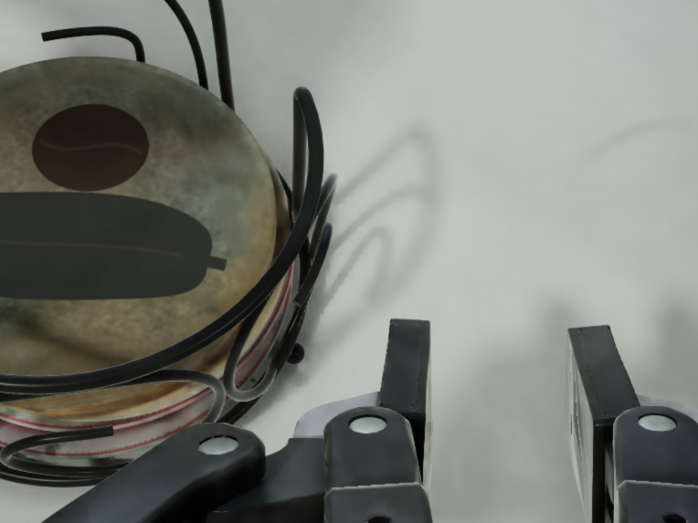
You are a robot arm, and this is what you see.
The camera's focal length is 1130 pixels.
Depth-wise, along the approach, the wire caddy at (24, 387) lies in front of the fingers by 0.011 m.
The gap between the jaw tips and the spot at pixel (270, 242) is about 0.101 m.
Getting the fingertips onto the spot at pixel (46, 131) requires moving 0.114 m left, 0.020 m up and 0.102 m forward.
The lateral and vertical move bringing the gripper in line with the wire caddy at (24, 387) is 0.089 m left and 0.008 m down.
Relative to where the gripper currently aims, the spot at pixel (239, 129) lies 0.065 m left and 0.019 m up.
In the gripper's forward direction, the gap from the tips to the spot at pixel (239, 129) measures 0.109 m.
